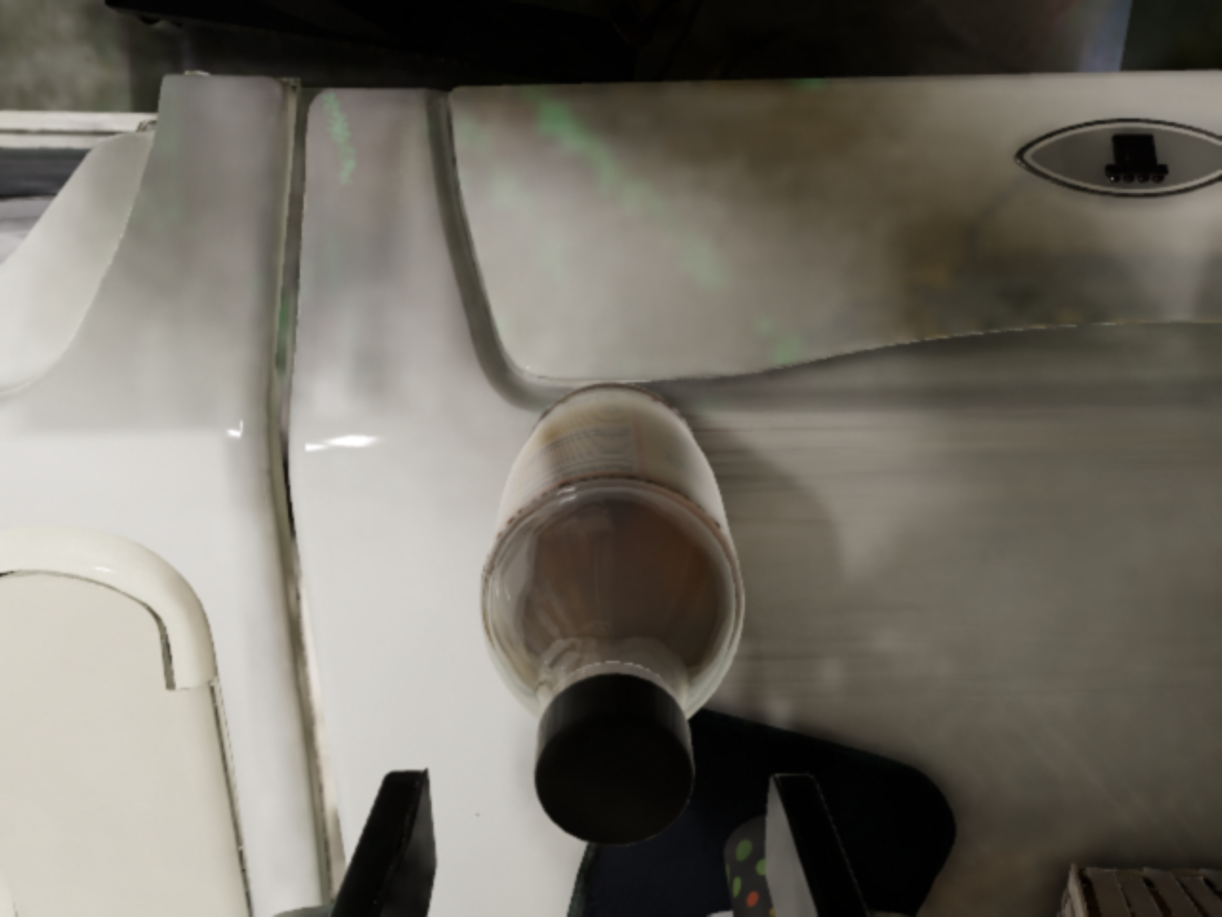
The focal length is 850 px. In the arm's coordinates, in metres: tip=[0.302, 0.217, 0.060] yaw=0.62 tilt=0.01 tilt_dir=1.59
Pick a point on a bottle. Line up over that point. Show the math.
Bottle: at (627, 507)
Going straight down, the gripper lands at: (602, 778)
Offset right in the picture ≈ 0.005 m
Offset up in the picture ≈ 0.028 m
Picture right, in the arm's axes = (cos(yaw), sin(yaw)) = (cos(0.62), sin(0.62)) = (0.814, 0.581)
Picture up, in the arm's axes = (-sin(yaw), cos(yaw)) = (-0.581, 0.814)
Move = offset right × picture right + offset up × picture up = 0.005 × (0.814, 0.581) + 0.028 × (-0.581, 0.814) = (-0.012, 0.026) m
Goal = tip + move = (0.302, 0.217) + (-0.012, 0.026) = (0.290, 0.243) m
Length of the move = √((-0.012)² + 0.026²) = 0.029 m
Lined up before the move (within 0.02 m)? 0.029 ≥ 0.02, so no
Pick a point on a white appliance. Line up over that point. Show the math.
White appliance: at (1001, 174)
Going straight down, the gripper lands at: (602, 778)
Offset right in the picture ≈ 0.162 m
Offset up in the picture ≈ 0.099 m
Picture right, in the arm's axes = (cos(yaw), sin(yaw)) = (cos(0.62), sin(0.62)) = (0.814, 0.581)
Picture up, in the arm's axes = (-sin(yaw), cos(yaw)) = (-0.581, 0.814)
Move = offset right × picture right + offset up × picture up = 0.162 × (0.814, 0.581) + 0.099 × (-0.581, 0.814) = (0.074, 0.175) m
Goal = tip + move = (0.302, 0.217) + (0.074, 0.175) = (0.376, 0.392) m
Length of the move = √(0.074² + 0.175²) = 0.190 m
Lined up before the move (within 0.02 m)? 0.190 ≥ 0.02, so no
